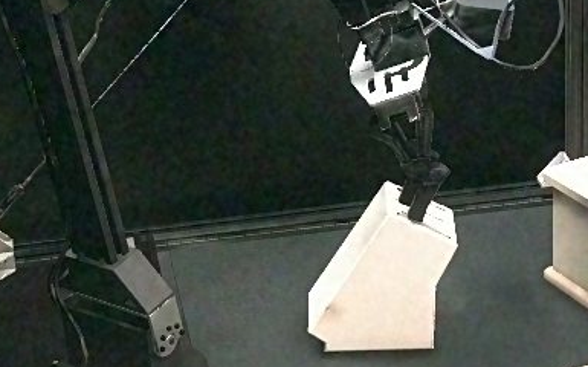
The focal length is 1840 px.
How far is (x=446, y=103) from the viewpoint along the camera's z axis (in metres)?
1.806

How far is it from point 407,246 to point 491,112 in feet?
0.997

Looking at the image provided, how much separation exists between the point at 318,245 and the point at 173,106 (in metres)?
0.195

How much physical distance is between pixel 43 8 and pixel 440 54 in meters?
0.662

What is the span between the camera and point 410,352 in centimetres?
160.0

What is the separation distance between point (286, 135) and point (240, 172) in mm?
58

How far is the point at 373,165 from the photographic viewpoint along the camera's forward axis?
1823 millimetres

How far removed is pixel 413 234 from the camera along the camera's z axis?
1.553 metres

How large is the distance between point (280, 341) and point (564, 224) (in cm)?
27.6

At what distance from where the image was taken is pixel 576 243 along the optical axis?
1652 millimetres

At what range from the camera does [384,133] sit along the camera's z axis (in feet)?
4.967

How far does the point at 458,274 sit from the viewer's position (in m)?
1.723

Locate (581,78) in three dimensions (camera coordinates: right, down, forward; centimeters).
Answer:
(27.8, -10.1, 179.8)

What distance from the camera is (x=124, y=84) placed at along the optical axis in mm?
1747

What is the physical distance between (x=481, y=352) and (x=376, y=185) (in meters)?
0.292

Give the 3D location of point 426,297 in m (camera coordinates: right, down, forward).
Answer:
(0.113, 0.097, 1.576)

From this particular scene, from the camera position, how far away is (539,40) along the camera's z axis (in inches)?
70.61

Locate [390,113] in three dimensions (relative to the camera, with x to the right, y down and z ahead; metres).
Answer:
(0.076, -0.055, 1.465)
